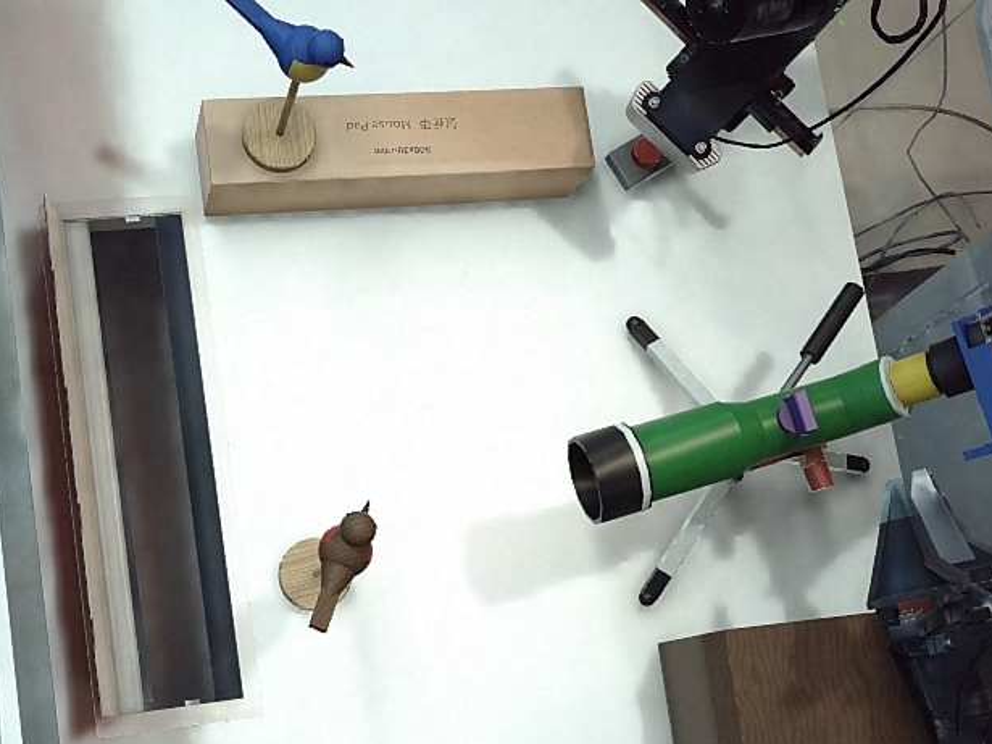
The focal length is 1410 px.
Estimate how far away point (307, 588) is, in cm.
103.3
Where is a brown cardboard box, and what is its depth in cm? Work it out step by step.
Position in the image: (468, 134)
Endpoints: (196, 158), (591, 143)
Size in pixels = √((591 − 196)² + (158 − 143)²) = 395 px
True size ≈ 30.1 cm
Depth = focal length × true size / size in pixels = 1410 × 30.1 / 395 = 107.4 cm
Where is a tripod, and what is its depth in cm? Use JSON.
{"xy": [820, 480], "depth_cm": 99.1}
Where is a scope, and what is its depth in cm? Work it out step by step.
Position in the image: (626, 483)
Endpoints: (572, 484), (893, 389)
Size in pixels = √((893 − 572)² + (484 − 389)²) = 335 px
True size ≈ 21.7 cm
Depth = focal length × true size / size in pixels = 1410 × 21.7 / 335 = 91.3 cm
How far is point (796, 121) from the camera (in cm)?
103.7
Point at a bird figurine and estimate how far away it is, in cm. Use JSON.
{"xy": [302, 580], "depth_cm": 103.4}
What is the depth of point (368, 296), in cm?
109.2
